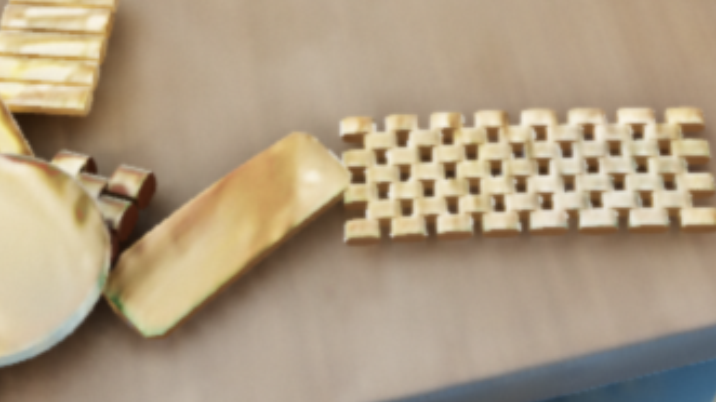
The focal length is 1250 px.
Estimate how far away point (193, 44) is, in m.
0.211
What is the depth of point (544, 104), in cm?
20.8
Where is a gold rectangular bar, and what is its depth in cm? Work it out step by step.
Pixel: (163, 264)
Opposite edges: (121, 254), (707, 140)
Size in the image = sqrt((707 - 121)^2 + (254 - 140)^2) = 597 px
Physical size ≈ 9.2 cm
Distance from the camera = focal length * physical size / size in the image = 1250 * 9.2 / 597 = 19.3 cm
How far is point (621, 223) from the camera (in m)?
0.197
